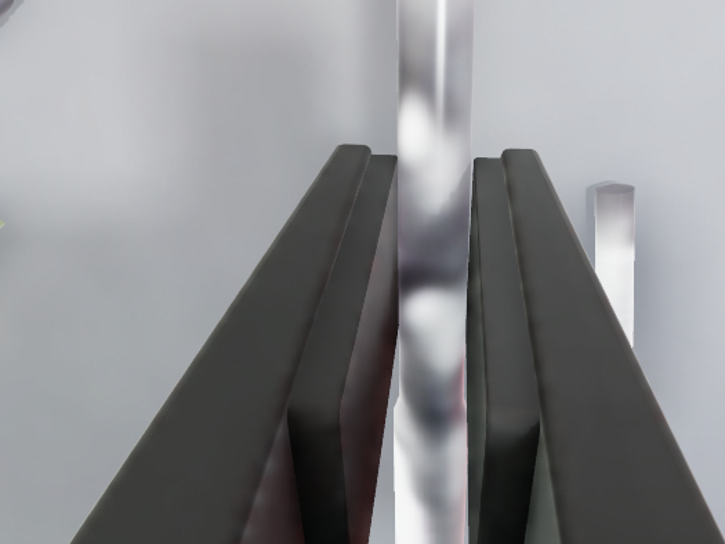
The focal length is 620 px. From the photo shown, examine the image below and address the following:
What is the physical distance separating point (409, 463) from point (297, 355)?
1.85 inches

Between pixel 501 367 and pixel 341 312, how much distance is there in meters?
0.012

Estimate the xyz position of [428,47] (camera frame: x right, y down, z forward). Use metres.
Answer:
(0.007, -0.023, 0.062)

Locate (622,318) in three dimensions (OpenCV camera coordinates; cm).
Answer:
(4.5, 0.8, 10.5)

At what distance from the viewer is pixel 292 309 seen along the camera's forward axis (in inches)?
1.70

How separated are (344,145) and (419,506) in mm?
48

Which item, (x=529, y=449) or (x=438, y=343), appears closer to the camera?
(x=529, y=449)

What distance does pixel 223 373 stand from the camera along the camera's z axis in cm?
3.8

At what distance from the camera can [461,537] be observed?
0.287 ft

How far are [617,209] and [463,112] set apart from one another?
0.046 m

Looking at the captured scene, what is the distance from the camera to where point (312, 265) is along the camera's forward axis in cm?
4.8

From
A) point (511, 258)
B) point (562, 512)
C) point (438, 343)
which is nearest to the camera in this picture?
point (562, 512)

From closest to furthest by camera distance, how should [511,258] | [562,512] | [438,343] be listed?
[562,512], [511,258], [438,343]

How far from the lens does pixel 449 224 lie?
0.225 ft

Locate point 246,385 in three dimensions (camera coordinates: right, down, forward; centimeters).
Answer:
(-0.7, 0.7, 3.7)

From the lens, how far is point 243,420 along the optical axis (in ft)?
0.113

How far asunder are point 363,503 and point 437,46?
43 mm

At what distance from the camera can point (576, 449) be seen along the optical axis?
31mm

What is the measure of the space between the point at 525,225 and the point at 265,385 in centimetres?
2.7

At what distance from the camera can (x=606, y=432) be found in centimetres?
3.2

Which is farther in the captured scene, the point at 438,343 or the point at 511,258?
the point at 438,343

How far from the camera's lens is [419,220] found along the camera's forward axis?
0.226 feet

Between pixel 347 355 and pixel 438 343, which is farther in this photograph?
pixel 438 343
